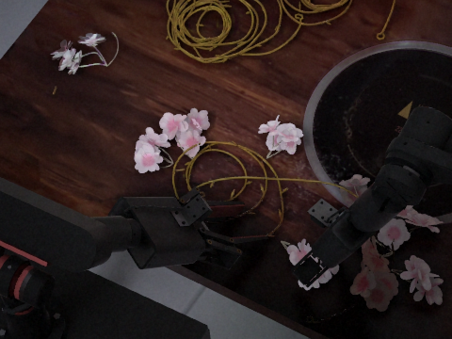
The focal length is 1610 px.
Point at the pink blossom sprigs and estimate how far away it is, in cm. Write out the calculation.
Position in the image: (281, 135)
Edges: (267, 139), (301, 130)
Apparent span = √((301 − 267)² + (139 − 130)²) = 35 px
True span ≈ 5.1 cm
Distance = focal length × true span ÷ apparent span = 1610 × 5.1 ÷ 35 = 234.6 cm
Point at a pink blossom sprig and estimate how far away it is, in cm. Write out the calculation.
Position in the image: (183, 128)
Edges: (175, 140), (202, 110)
Apparent span = √((202 − 175)² + (140 − 110)²) = 40 px
True span ≈ 5.9 cm
Distance = focal length × true span ÷ apparent span = 1610 × 5.9 ÷ 40 = 237.5 cm
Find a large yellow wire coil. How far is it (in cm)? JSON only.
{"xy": [176, 8], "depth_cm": 244.2}
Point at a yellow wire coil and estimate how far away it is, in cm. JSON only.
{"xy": [315, 9], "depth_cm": 241.9}
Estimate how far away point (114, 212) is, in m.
2.10
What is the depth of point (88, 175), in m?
2.31
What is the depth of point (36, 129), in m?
2.36
